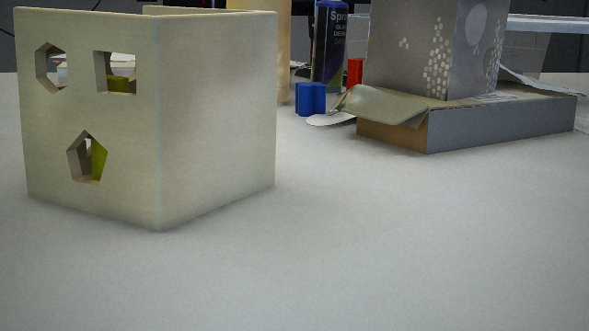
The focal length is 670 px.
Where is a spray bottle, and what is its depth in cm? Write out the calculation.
Location: (325, 36)
Endpoints: (313, 45), (344, 47)
Size in pixels = √((344 - 313)² + (47 - 45)²) = 31 px
True size ≈ 4.9 cm
Depth = focal length · true size / size in pixels = 670 · 4.9 / 31 = 105.9 cm
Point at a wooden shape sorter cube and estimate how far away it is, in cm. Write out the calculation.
Location: (194, 104)
Endpoints: (20, 118), (277, 118)
Size in pixels = 277 - 20 = 257 px
True size ≈ 19.3 cm
Depth = focal length · true size / size in pixels = 670 · 19.3 / 257 = 50.3 cm
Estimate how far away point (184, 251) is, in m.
0.419
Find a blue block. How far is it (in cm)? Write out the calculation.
Location: (316, 102)
Endpoints: (295, 99), (325, 99)
Size in pixels = 325 - 295 = 30 px
True size ≈ 4.1 cm
Depth = focal length · true size / size in pixels = 670 · 4.1 / 30 = 91.6 cm
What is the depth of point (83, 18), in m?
0.446
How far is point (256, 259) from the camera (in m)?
0.409
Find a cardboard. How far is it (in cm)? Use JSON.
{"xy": [519, 109], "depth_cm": 74.0}
